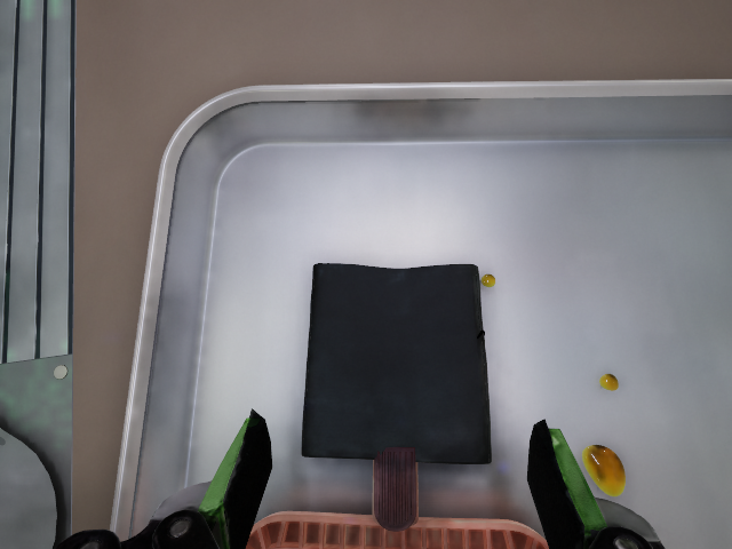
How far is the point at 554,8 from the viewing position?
263 millimetres

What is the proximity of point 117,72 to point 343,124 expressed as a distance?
0.150 metres

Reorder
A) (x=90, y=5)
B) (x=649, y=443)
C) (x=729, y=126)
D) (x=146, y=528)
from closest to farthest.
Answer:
(x=146, y=528)
(x=649, y=443)
(x=729, y=126)
(x=90, y=5)

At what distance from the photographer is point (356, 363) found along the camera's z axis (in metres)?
0.204

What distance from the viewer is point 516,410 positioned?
21.6 cm

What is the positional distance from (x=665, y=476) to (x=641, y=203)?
0.131m

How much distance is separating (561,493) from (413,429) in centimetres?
8.6

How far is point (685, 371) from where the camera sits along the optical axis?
0.214 metres

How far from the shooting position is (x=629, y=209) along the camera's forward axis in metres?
0.232

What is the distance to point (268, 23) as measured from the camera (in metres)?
0.276

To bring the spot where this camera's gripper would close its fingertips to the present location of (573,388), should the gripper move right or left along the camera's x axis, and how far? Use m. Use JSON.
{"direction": "right", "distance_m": 0.088}

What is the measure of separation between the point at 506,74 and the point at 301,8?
0.427ft

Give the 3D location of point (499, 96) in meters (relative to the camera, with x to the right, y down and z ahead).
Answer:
(0.067, -0.089, 0.226)

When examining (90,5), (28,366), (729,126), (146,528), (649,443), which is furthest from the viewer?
(28,366)

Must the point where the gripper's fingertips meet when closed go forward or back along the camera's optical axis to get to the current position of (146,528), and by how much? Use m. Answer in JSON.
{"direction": "back", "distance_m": 0.048}

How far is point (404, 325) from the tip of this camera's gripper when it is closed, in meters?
0.057

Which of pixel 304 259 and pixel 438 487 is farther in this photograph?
pixel 304 259

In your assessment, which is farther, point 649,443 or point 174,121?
point 174,121

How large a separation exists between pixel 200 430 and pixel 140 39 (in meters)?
0.237

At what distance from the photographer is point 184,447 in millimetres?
222

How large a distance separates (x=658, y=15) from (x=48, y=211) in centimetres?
50.1

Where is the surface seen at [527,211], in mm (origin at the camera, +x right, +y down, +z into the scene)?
(84, -33, 236)

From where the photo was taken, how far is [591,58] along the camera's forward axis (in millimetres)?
254

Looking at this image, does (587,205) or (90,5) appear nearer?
(587,205)

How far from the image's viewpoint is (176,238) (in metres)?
0.228

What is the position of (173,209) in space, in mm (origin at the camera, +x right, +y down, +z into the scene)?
(-97, -32, 227)

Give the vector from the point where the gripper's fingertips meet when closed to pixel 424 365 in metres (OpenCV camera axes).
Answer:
(0.015, -0.011, 0.043)
